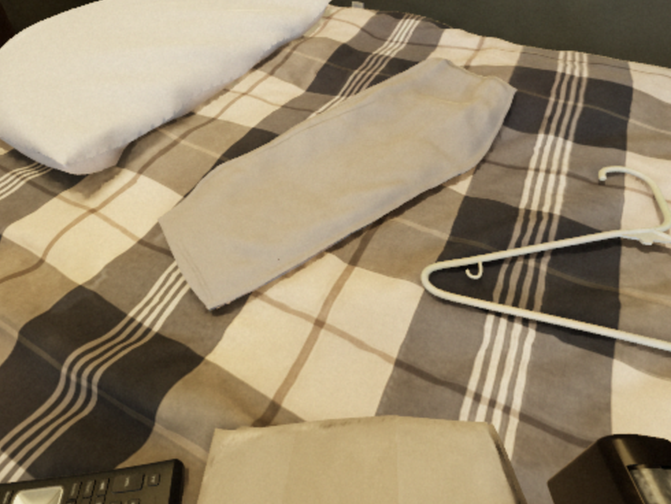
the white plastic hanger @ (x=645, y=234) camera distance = 42.3 centimetres
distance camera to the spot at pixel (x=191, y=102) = 57.3 centimetres
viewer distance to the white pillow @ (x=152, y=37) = 58.0 centimetres
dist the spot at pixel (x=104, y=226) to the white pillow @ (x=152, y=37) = 35.2 centimetres
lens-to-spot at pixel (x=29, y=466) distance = 30.6 centimetres
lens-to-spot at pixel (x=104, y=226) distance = 44.4 centimetres
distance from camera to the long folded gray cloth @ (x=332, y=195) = 45.9 centimetres
